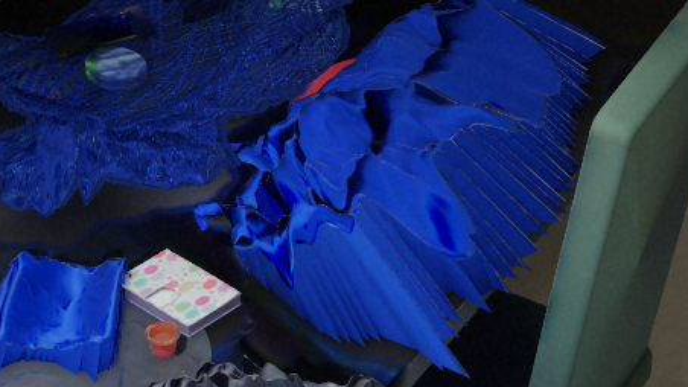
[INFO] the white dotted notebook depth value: 3.23 meters.
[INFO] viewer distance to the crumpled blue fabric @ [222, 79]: 3.67 meters.
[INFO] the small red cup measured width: 0.05 meters.
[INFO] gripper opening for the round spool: 0.10 meters.
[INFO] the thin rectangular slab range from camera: 3.79 meters.
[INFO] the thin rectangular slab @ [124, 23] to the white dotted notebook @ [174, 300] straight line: 0.73 meters.
